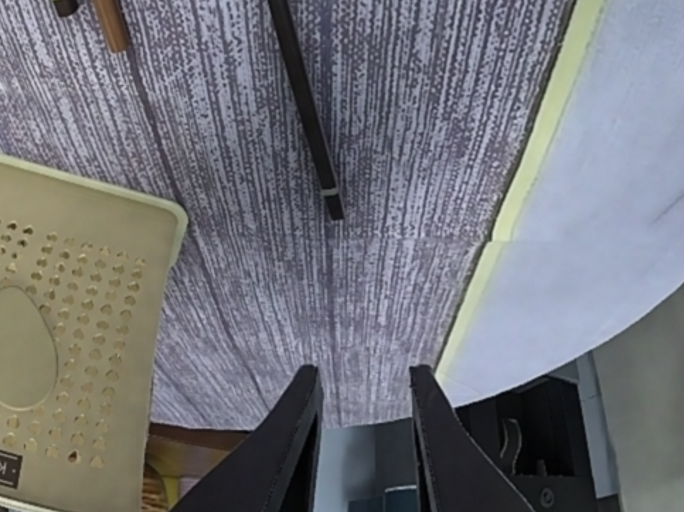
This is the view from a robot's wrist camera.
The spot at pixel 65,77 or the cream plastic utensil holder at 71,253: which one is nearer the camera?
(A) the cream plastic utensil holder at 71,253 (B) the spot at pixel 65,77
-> (B)
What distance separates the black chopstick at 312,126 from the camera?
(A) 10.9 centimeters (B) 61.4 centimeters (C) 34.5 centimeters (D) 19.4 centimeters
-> (D)
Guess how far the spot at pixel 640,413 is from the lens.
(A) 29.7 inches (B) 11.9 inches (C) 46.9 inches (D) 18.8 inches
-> (A)
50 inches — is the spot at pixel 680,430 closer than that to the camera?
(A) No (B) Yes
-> (B)
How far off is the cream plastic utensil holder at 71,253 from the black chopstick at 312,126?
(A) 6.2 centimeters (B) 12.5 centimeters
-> (B)
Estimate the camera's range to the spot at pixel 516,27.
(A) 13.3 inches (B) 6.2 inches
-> (B)
